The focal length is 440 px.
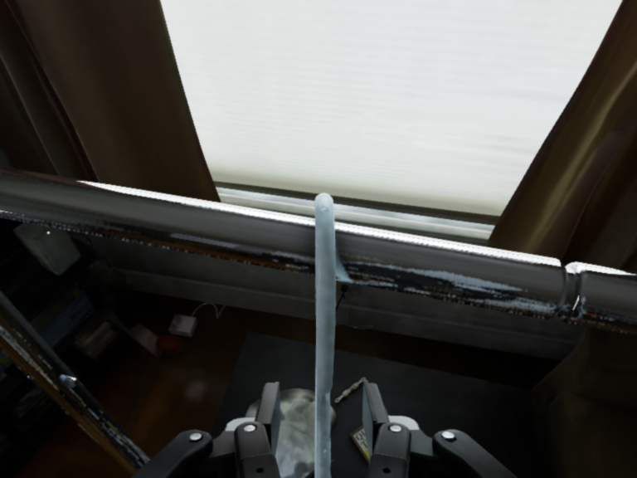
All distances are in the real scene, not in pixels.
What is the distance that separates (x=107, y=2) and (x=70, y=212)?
98.1 cm

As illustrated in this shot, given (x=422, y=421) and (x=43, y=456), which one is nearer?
(x=422, y=421)

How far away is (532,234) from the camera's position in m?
1.10

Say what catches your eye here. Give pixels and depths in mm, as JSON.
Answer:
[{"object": "white hanger", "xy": [322, 305], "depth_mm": 146}, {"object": "chrome clothes rack", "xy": [445, 270], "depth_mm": 147}]

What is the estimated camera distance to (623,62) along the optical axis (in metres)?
0.76

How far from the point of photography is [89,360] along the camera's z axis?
6.054ft

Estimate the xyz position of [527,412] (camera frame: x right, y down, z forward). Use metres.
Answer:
(0.622, 0.516, 1.295)

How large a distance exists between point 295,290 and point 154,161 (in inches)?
34.24

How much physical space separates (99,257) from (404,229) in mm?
1073

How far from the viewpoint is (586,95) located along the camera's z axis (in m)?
0.86

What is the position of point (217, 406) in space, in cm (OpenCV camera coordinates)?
(-40.5, 67.2, 175.4)

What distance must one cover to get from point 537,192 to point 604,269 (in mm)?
1019

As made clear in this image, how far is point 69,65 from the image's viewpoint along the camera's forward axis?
980mm

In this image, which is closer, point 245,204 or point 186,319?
point 245,204

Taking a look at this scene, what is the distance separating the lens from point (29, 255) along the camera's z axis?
1.44m

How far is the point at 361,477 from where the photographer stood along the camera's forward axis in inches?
46.36

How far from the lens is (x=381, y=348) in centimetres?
192.9

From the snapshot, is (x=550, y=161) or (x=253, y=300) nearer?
(x=550, y=161)
